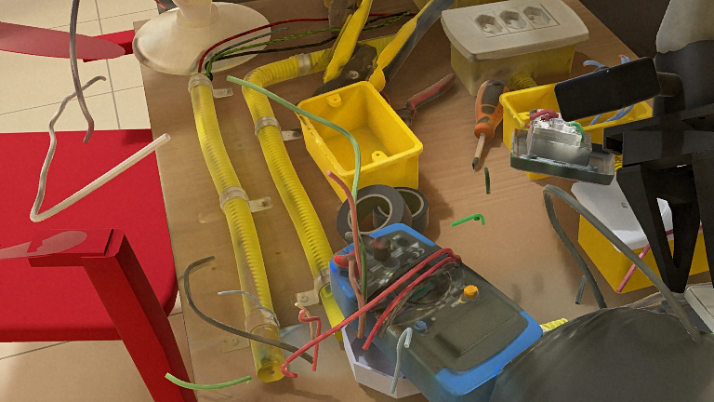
Distance of the point at 135,241 relative to the white triple outlet plate at pixel 481,32?
(A) 0.675 meters
(B) 0.377 meters
=> A
What's the camera depth reading for the point at 44,328?
(A) 5.398 meters
(B) 1.140 meters
(C) 2.480 meters
=> B
Say which is more distant from the camera: the point at 135,241 or the white triple outlet plate at pixel 481,32.
(A) the point at 135,241
(B) the white triple outlet plate at pixel 481,32
=> A
From where this photo was taken, how far away is the point at 657,106?
(A) 0.533 meters
(B) 0.304 meters
(C) 0.099 meters
(D) 0.174 meters
=> A
Please tell me the depth of the point at 117,40 as seen from the camera.
(A) 1.358 meters
(B) 2.647 meters
=> A
Out of the point at 31,331 and the point at 454,18, which one is the farther away?
(A) the point at 454,18
(B) the point at 31,331
=> B
Looking at this photo, what's the depth of the point at 272,40?
(A) 1.806 meters
(B) 0.861 meters
=> B
How far is it from the point at 44,328 over to the point at 117,40?
(A) 0.872 meters
(B) 0.138 meters
(C) 0.472 meters
(D) 0.256 meters
=> C
